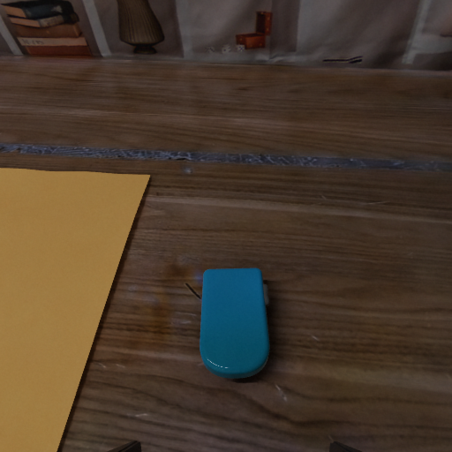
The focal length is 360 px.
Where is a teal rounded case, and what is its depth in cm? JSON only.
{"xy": [239, 347], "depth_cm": 26.4}
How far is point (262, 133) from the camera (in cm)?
48.9
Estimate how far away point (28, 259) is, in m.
0.357
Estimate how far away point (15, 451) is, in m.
0.248
